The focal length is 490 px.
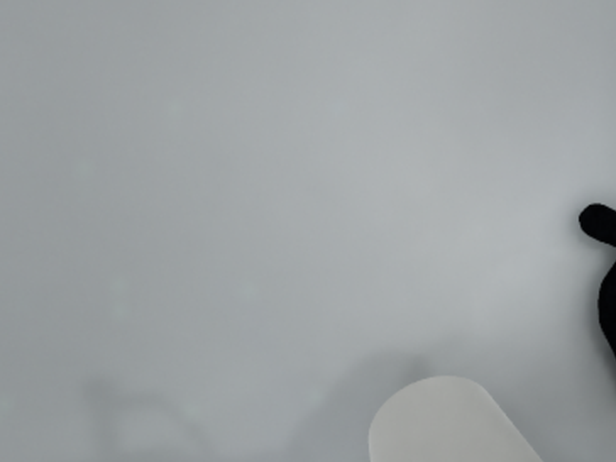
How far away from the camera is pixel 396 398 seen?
16.4cm

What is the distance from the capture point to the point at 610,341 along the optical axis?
0.211 m

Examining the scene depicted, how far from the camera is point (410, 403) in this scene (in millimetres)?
156

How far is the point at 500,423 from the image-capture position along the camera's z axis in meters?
0.140

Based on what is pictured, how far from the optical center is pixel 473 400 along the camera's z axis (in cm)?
15.1
